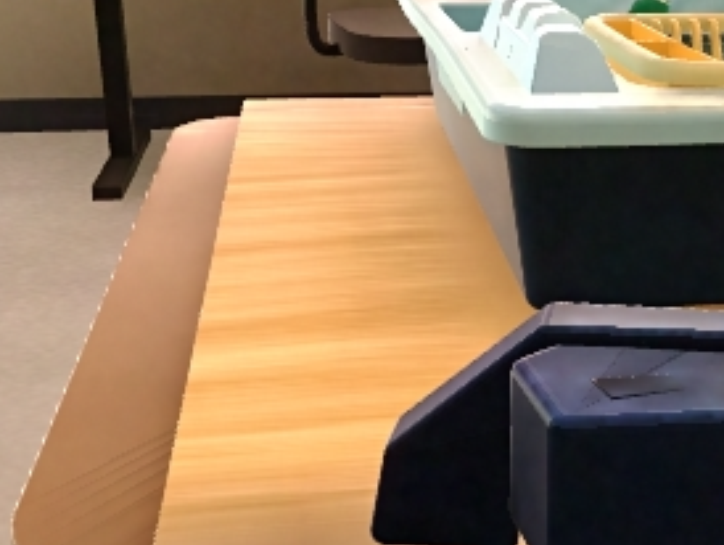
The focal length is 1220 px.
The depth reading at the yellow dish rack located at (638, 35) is 20.1 inches.
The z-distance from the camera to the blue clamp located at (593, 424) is 8.3 inches.
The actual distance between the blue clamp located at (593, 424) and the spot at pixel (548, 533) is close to 0.9 inches.
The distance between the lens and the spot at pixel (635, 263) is 17.0 inches.
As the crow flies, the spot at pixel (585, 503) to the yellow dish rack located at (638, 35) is 13.2 inches.
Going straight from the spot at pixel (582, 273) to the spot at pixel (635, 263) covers 0.8 inches.
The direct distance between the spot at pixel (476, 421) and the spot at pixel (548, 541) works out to 1.4 inches.
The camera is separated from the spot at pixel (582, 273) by 17.1 inches.
